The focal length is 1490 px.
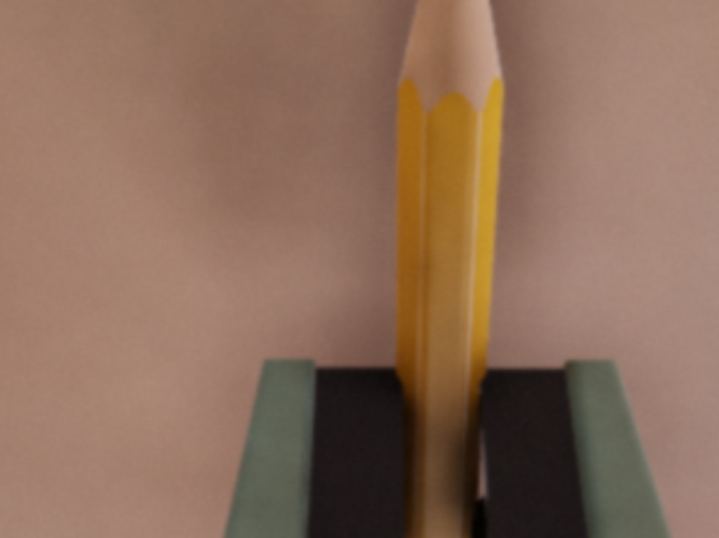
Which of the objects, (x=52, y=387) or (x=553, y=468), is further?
(x=52, y=387)

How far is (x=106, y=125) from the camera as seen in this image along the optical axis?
0.13m

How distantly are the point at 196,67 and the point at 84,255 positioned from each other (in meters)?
0.03

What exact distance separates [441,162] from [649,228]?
37mm

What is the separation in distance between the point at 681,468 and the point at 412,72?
72 mm

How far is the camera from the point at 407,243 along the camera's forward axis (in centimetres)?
11.7

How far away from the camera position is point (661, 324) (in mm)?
147

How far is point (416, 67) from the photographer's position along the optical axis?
0.11 m

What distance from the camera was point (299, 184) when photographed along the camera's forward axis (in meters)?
0.14

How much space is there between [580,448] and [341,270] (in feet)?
0.11

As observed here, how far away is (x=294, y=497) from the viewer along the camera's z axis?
0.12 meters

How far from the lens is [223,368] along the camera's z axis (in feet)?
0.50

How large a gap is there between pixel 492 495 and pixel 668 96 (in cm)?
3.9

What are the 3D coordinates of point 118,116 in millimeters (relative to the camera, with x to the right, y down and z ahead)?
(-21, -14, 133)

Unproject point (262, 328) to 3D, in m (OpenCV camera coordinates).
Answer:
(-0.010, 0.006, 0.149)

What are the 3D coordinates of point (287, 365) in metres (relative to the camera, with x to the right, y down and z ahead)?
(-0.006, 0.008, 0.128)

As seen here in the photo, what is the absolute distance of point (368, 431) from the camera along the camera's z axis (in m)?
0.12

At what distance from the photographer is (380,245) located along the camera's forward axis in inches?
5.58

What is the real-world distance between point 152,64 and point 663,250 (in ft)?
0.17
